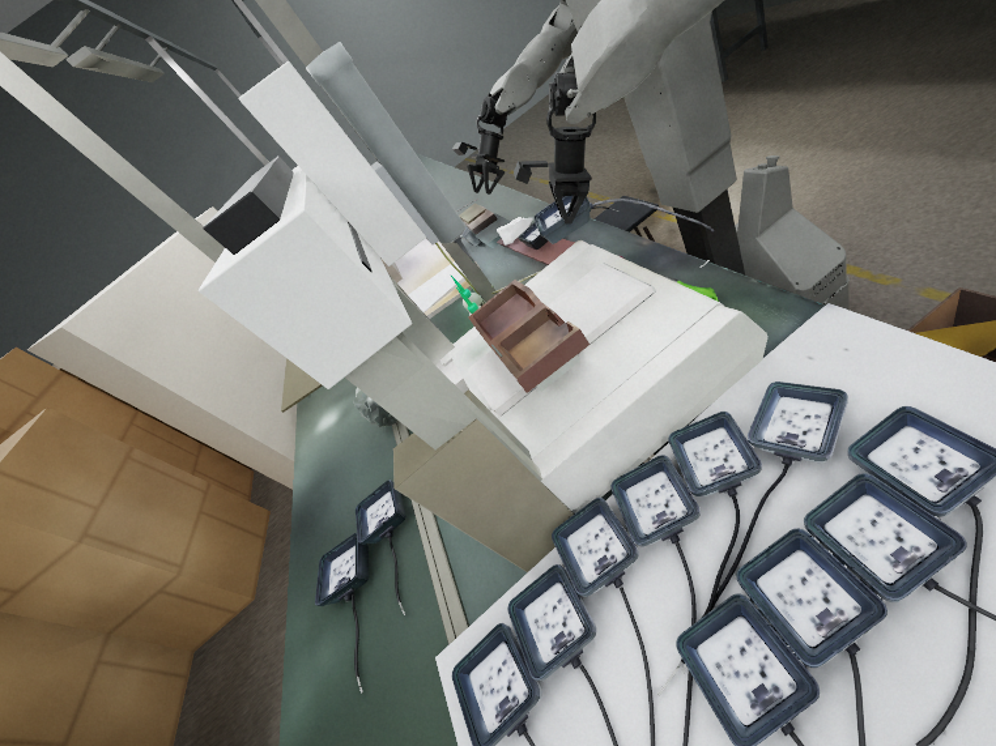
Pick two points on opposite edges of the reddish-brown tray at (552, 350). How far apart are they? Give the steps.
Actual size ≈ 12.4 cm
Opposite edges: (499, 358), (555, 313)
Apparent size = √((555 − 499)² + (358 − 313)²) = 72 px
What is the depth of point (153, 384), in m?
1.75
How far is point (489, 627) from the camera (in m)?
0.68
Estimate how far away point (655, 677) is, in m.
0.54
